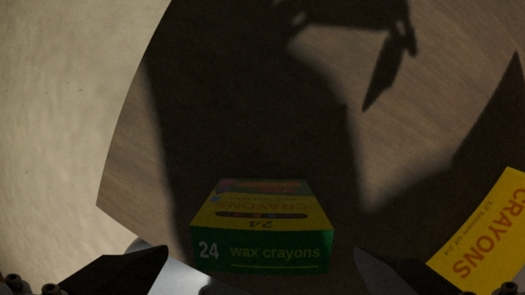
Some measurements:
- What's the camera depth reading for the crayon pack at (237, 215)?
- ~12.0 cm
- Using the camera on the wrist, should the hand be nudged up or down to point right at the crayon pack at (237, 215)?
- up
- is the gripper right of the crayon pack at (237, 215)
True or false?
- true
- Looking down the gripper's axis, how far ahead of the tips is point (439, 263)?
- ~8.3 cm
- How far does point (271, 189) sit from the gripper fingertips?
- ~6.4 cm
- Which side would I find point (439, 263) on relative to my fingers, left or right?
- right
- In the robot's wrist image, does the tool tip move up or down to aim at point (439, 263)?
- down
